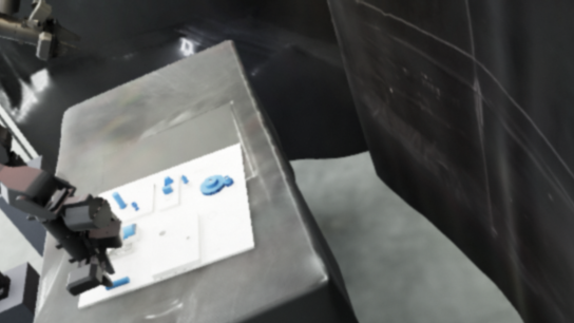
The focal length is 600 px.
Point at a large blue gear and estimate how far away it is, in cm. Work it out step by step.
Position in the image: (218, 185)
Endpoints: (200, 191), (223, 179)
Apparent span = sqrt((223 - 200)^2 + (191 - 179)^2) = 26 px
Physical span ≈ 5.9 cm
Depth = focal length * physical span / apparent span = 600 * 5.9 / 26 = 136.2 cm
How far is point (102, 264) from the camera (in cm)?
115.8
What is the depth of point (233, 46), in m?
1.968
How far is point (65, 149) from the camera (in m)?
1.794
